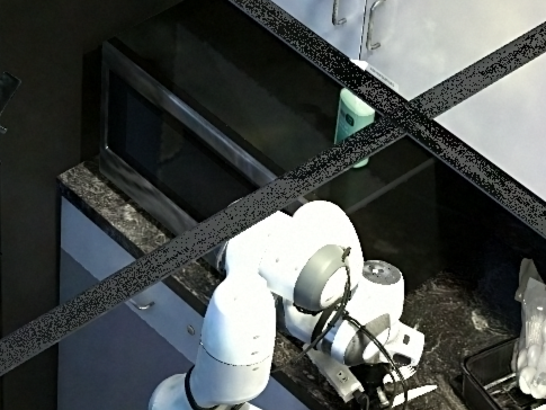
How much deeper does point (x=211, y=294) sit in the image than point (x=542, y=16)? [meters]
0.62 meters.
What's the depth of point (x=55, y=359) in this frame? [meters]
4.73 meters.
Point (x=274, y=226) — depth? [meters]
3.33 meters.
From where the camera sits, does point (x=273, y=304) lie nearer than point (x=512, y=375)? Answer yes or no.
Yes.
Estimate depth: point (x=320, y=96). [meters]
4.05 meters.
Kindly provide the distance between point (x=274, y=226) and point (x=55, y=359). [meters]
1.50 meters.
